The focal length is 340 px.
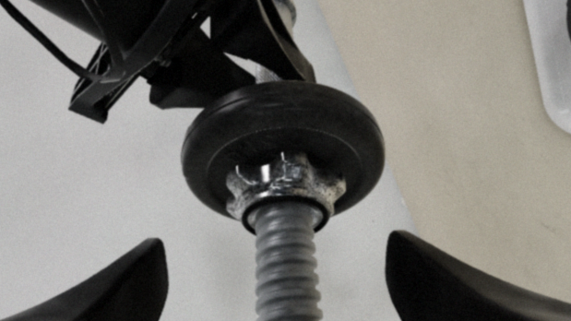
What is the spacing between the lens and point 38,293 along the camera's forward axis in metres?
0.479

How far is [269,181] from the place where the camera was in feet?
0.435

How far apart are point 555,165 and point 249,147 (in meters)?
0.316

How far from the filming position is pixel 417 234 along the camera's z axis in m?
0.590

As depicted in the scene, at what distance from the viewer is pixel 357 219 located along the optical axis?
57.8 centimetres

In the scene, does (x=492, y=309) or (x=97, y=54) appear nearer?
(x=492, y=309)

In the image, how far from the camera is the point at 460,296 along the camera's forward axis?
78 millimetres

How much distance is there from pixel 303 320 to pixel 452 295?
0.162 ft

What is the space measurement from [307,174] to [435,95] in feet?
1.166

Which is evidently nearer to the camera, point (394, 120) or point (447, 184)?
point (447, 184)

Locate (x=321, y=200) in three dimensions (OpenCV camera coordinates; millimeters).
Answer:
(14, 16, 136)

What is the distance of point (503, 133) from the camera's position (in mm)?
358

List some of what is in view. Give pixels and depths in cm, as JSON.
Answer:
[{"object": "silver star nut", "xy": [263, 184], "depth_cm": 13.3}, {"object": "silver dumbbell bar", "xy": [291, 291], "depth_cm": 11.4}]

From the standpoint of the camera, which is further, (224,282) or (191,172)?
(224,282)

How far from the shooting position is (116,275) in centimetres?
8.8

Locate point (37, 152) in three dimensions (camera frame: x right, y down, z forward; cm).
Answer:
(-38.3, -1.2, 50.9)

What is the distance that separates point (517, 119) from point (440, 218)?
8.51 inches

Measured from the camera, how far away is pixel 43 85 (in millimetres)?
526
